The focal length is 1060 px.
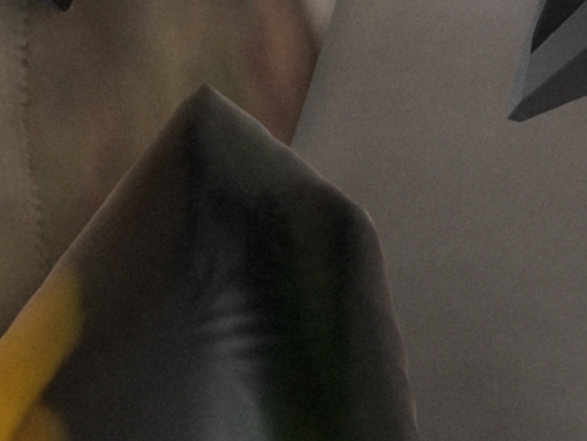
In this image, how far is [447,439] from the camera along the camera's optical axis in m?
0.251

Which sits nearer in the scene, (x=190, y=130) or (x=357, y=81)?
(x=190, y=130)

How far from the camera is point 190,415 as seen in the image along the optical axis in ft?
0.494

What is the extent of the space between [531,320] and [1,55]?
0.140m

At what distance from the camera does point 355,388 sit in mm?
155

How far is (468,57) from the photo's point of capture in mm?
314

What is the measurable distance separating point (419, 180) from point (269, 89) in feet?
0.164

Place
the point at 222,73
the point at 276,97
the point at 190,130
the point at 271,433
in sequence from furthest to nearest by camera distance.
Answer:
the point at 276,97
the point at 222,73
the point at 190,130
the point at 271,433

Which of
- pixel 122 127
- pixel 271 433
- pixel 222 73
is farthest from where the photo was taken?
pixel 222 73

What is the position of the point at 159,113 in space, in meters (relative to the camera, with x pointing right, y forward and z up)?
(-0.032, 0.250, 0.025)

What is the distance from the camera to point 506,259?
0.893 ft

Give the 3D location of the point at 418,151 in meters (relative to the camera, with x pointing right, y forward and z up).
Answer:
(0.035, 0.301, 0.020)

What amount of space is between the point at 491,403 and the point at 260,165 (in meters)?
0.104

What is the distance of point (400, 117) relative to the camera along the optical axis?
1.016 feet

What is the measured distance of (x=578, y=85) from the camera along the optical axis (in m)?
0.165

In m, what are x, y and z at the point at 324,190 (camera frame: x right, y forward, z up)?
(0.005, 0.177, 0.005)

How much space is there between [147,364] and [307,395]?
25 mm

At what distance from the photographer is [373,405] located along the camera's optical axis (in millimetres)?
155

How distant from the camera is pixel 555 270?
266 mm

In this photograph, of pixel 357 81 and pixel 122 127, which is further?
pixel 357 81

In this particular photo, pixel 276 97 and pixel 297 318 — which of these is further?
pixel 276 97

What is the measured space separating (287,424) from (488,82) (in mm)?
181

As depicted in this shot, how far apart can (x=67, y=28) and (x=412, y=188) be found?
0.116 meters
